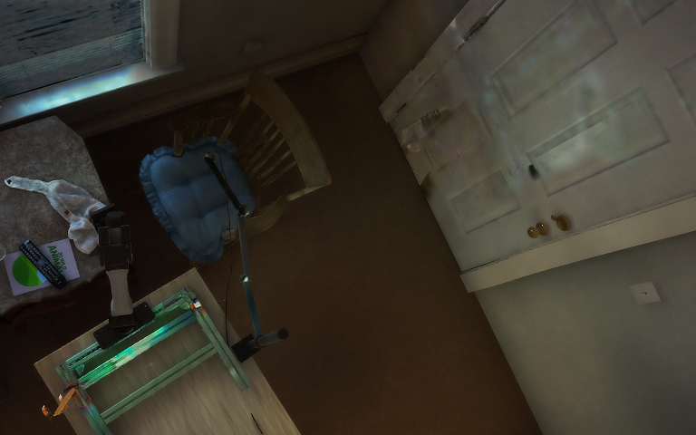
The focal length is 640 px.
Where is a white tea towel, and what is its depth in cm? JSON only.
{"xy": [79, 206], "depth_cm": 241.8}
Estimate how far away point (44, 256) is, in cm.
234.1
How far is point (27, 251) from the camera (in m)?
2.33
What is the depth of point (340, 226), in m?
3.33
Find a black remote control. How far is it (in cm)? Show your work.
Pixel: (33, 252)
Opposite edges: (23, 242), (63, 287)
Span in the image = sqrt((63 - 23)^2 + (287 - 242)^2) = 60 px
True span ≈ 21.6 cm
Distance from the camera = focal length * true span / span in the image = 640 * 21.6 / 60 = 230.4 cm
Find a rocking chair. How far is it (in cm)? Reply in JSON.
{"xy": [279, 105], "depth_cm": 244.1}
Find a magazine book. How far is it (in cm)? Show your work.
Pixel: (19, 277)
Opposite edges: (22, 252), (33, 290)
Span in the image = sqrt((33 - 22)^2 + (290 - 252)^2) = 40 px
True span ≈ 14.5 cm
Distance from the camera = focal length * true span / span in the image = 640 * 14.5 / 40 = 232.0 cm
